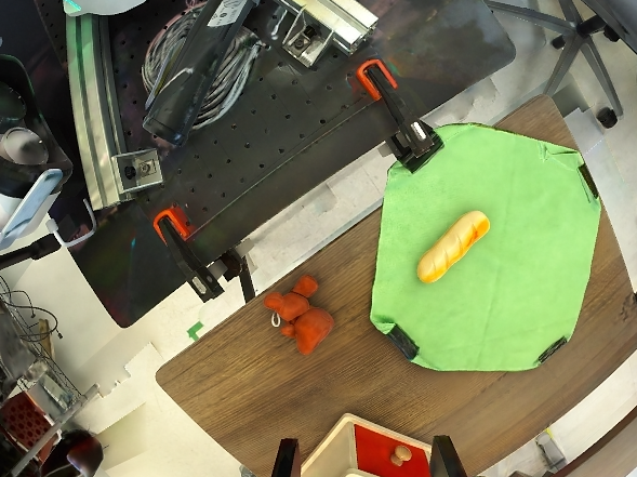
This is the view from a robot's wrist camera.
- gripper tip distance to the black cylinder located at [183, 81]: 13 inches
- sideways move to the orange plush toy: 2 inches left
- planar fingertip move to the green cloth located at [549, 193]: 9 inches right, 5 inches up
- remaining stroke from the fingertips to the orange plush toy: 9 inches
